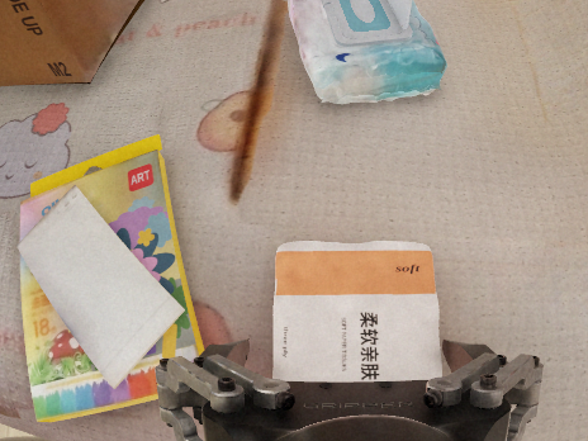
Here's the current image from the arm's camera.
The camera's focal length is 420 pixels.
(1) Range to the spot at pixel x=121, y=264?
a. 865 millimetres
b. 257 millimetres
c. 472 millimetres
Solution: b
(2) I want to know how far the crayon box located at x=151, y=224 is from the camera.
a. 272 millimetres
b. 525 millimetres
Solution: a
(3) Which sits further from the lens, the spot at pixel x=416, y=319 or the baby wipes pack located at x=377, y=47?
a. the baby wipes pack located at x=377, y=47
b. the spot at pixel x=416, y=319
Solution: a
(4) Is the camera more than 620 millimetres away from the spot at pixel x=71, y=222?
a. No
b. Yes
Solution: a
(5) I'd like to know the distance between the crayon box located at x=151, y=224 and the white rectangular slab located at x=83, y=265.
a. 26 millimetres
b. 55 millimetres
c. 117 millimetres
d. 12 millimetres
Solution: b
